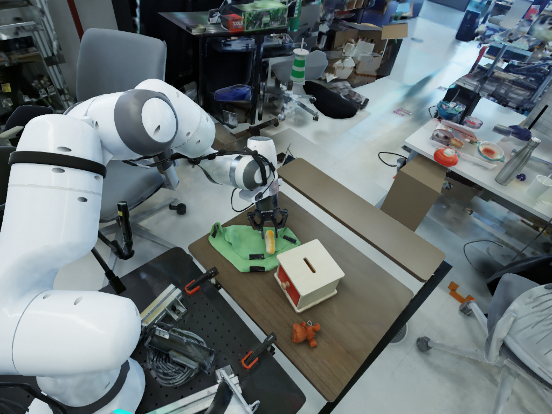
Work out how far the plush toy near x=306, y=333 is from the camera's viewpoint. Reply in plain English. Seen from the camera, the plush toy near x=306, y=333 lies at a depth of 33 inches.
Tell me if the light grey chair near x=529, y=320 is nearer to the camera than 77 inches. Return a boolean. true
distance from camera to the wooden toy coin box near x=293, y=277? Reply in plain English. The camera sees the wooden toy coin box near x=293, y=277 at a depth of 34 inches.
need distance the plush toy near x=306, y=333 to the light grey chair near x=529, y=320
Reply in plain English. The direct distance between the plush toy near x=306, y=333 and the light grey chair near x=529, y=320 works out to 34 inches.
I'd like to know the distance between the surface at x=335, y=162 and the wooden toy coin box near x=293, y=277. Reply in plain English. Going straight from the surface at x=335, y=162 to the wooden toy coin box near x=293, y=277 covers 74 inches.
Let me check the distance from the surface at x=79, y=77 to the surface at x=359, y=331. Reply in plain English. The vector from the surface at x=79, y=77 to the surface at x=359, y=331 has a length of 64 inches.
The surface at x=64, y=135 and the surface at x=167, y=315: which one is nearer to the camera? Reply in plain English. The surface at x=64, y=135 and the surface at x=167, y=315 differ in depth, and the closer of them is the surface at x=64, y=135.
